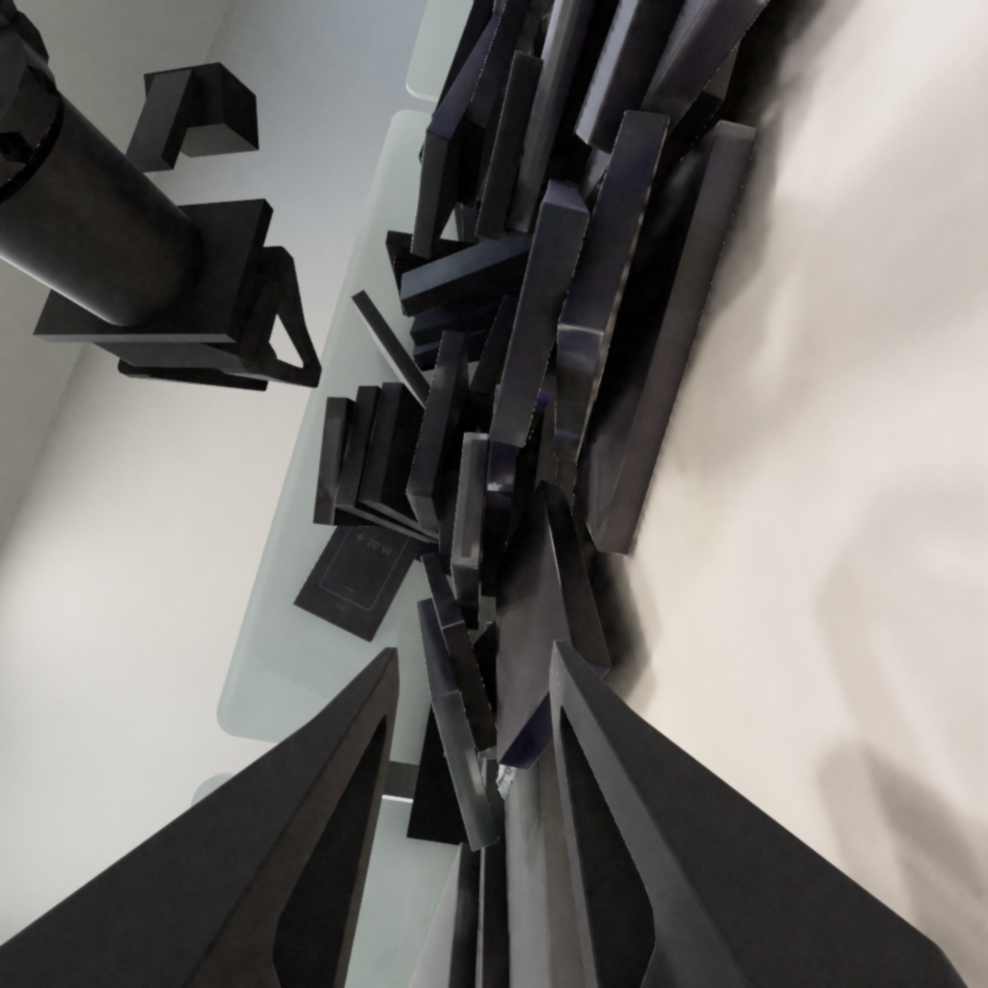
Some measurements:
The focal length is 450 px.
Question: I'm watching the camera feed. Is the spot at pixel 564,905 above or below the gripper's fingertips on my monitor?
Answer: below

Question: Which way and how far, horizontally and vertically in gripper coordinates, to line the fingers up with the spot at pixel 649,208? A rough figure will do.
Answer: right by 9 cm; up by 13 cm

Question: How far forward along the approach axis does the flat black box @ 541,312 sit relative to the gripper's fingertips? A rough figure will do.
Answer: 10 cm

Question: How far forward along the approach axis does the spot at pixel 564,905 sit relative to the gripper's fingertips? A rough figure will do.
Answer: 3 cm

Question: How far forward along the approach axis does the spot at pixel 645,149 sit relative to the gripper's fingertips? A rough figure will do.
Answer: 12 cm

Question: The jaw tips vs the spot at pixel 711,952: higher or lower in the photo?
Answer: higher

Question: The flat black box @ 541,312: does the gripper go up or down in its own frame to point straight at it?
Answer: up

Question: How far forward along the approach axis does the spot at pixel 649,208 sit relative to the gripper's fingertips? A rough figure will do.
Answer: 20 cm

